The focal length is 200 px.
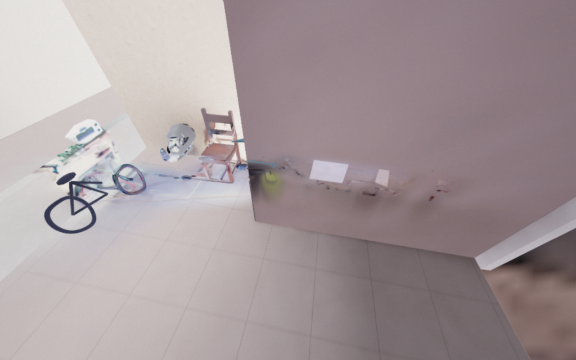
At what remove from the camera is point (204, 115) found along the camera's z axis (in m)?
2.641

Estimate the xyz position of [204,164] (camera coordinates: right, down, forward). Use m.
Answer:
(-1.183, -0.219, 2.784)

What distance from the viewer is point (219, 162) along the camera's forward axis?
272.0 cm

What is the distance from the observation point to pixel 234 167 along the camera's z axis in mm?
2972

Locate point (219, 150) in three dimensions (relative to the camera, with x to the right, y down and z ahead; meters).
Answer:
(-0.991, -0.425, 2.827)

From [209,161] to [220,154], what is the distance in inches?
7.18

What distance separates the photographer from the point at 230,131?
2787mm

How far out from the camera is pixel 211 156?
2732mm

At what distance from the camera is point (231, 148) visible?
2.872m

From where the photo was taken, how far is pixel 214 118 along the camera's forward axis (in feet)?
8.765

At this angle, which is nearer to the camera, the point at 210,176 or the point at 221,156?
the point at 221,156

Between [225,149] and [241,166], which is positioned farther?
[241,166]

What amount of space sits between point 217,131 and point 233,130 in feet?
0.812

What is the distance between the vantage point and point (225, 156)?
2740 mm

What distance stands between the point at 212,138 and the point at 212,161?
0.418m

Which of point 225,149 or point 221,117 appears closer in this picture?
point 221,117

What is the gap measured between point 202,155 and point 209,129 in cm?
39.8
